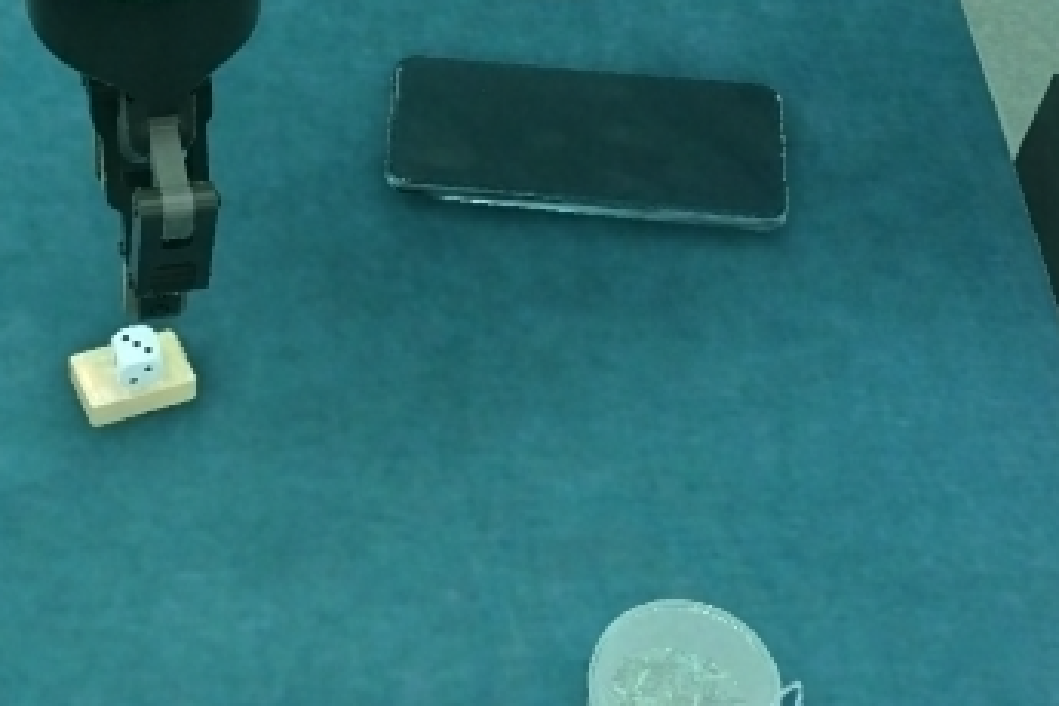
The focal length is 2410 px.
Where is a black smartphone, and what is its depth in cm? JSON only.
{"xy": [489, 108], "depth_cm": 100.7}
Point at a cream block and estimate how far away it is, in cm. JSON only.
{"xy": [105, 406], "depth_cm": 90.7}
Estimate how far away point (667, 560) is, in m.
0.887
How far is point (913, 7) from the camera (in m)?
1.061
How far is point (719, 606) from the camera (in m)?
0.876
